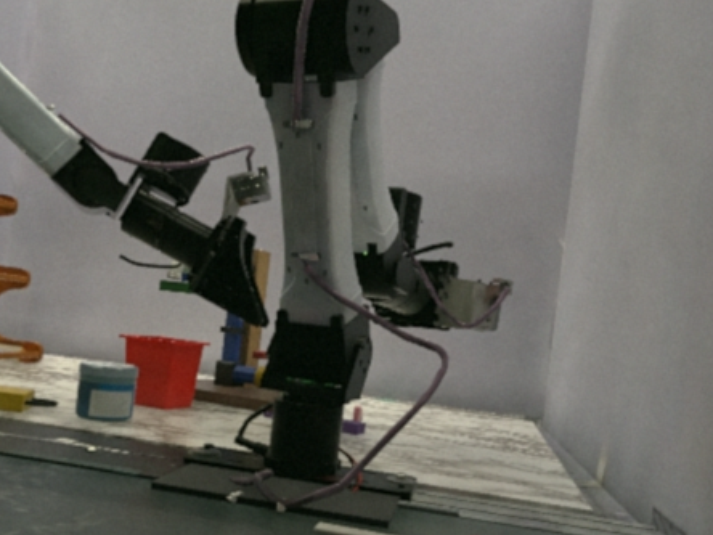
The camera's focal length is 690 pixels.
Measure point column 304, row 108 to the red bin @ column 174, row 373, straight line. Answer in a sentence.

A straight line from point column 304, row 108 to the red bin @ column 174, row 373 would be 48.8 cm long.

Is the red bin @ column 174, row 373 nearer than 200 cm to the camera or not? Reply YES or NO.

YES.

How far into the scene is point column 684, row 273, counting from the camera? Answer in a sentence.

The picture puts point column 684, row 273 at a depth of 60.0 cm.

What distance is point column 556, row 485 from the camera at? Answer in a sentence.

The z-distance from the camera to point column 556, row 485 is 69.4 cm.

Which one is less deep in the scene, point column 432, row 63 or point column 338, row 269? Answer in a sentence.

The nearer to the camera, of point column 432, row 63 and point column 338, row 269, is point column 338, row 269.

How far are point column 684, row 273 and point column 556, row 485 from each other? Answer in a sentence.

The vector from point column 684, row 273 to point column 556, row 485 has a length of 24.9 cm.

